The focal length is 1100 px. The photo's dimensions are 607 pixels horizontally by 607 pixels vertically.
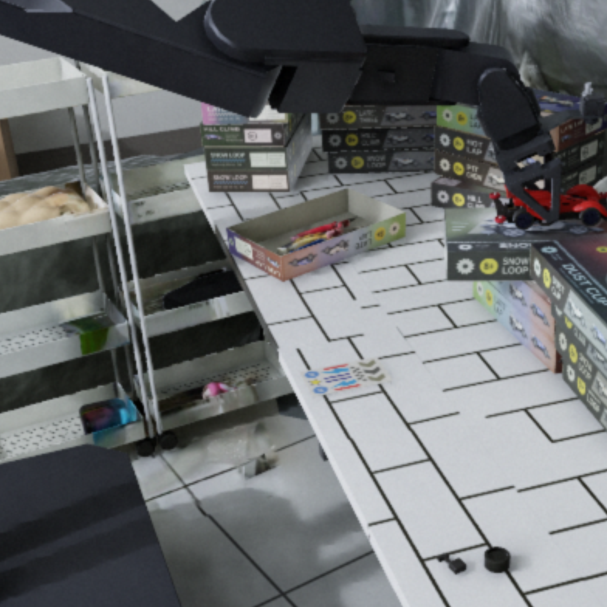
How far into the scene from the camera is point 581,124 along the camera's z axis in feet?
5.349

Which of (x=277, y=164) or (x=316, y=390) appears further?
(x=277, y=164)

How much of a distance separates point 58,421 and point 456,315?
1.269 metres

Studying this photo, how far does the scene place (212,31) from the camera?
1.112 m

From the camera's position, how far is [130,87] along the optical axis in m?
2.079

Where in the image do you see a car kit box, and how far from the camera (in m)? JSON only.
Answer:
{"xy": [497, 307], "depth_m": 1.404}

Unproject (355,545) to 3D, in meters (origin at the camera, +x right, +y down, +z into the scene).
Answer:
(0.098, 0.459, 2.069)

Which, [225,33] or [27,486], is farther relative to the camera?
[27,486]

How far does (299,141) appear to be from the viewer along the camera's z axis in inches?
76.11

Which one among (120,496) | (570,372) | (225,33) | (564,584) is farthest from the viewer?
(120,496)

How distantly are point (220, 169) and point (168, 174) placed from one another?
530mm

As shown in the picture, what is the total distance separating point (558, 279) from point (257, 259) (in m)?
0.546

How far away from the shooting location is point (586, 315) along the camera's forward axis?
43.39 inches

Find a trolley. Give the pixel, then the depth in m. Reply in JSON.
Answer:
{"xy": [65, 330], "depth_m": 2.336}

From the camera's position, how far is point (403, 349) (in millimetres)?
1365

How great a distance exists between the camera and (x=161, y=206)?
2191mm

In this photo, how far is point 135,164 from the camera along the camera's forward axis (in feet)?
9.269

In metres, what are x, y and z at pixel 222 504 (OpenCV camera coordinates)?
(-0.164, 0.404, 2.217)

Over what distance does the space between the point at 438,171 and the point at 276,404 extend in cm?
92.7
